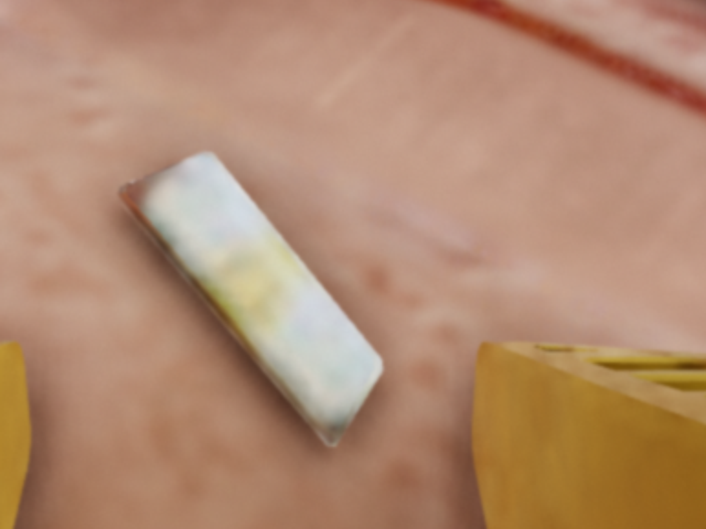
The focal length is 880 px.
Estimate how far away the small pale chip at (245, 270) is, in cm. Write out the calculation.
Real size ≈ 4.0 cm
Edges: (159, 170), (360, 405)
Size in pixels = √((360 - 159)² + (405 - 170)²) = 309 px
Depth = focal length × real size / size in pixels = 880 × 4.0 / 309 = 11.4 cm
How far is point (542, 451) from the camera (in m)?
0.073
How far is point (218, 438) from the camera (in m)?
0.108
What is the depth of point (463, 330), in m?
0.114
